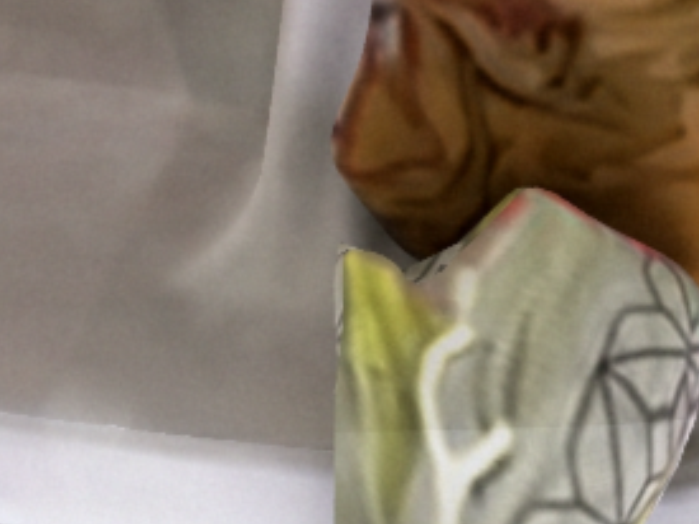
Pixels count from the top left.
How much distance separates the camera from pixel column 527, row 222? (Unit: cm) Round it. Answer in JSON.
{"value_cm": 17}
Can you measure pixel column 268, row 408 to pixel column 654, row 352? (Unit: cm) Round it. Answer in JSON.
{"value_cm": 10}
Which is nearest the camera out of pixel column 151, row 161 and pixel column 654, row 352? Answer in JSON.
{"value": "pixel column 654, row 352"}
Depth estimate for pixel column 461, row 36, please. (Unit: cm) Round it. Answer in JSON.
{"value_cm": 18}
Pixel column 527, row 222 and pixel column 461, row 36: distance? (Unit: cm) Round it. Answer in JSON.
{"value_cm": 4}
